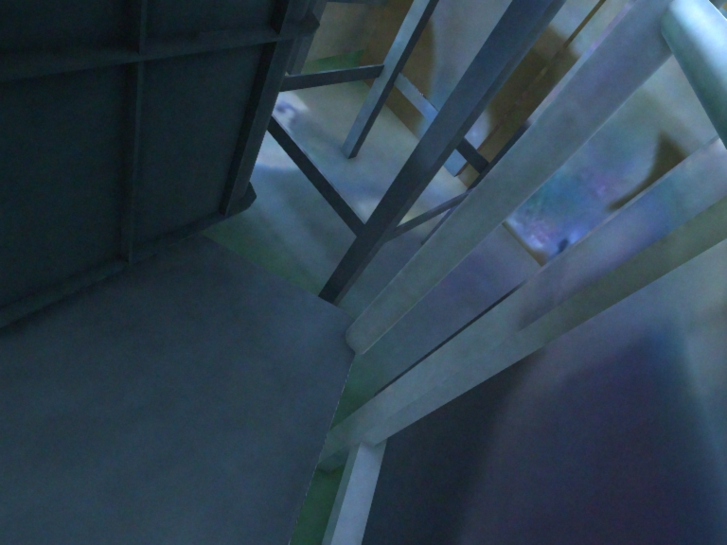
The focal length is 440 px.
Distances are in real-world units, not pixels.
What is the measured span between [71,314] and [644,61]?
464 millimetres

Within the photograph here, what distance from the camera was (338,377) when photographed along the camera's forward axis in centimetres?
46.9

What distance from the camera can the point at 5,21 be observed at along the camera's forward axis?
19.2cm

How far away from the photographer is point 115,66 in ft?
0.816

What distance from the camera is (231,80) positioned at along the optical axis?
33.1 cm

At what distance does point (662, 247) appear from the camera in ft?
0.698

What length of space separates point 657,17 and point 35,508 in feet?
1.610

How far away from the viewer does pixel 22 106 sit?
226 mm

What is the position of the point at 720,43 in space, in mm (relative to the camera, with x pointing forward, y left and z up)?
(164, -135, 87)

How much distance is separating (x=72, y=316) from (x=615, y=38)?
456 mm

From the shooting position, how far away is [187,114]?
32.3cm

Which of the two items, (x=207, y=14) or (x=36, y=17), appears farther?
(x=207, y=14)

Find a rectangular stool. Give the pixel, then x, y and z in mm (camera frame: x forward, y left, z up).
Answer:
(509, 33), at (339, -114, 186)

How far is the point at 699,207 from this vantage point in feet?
0.649

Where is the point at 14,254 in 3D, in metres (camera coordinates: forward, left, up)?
(0.300, 0.240, 0.012)

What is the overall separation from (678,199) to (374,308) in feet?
0.929

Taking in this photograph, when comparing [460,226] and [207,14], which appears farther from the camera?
[460,226]

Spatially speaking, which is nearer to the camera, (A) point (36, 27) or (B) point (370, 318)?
(A) point (36, 27)
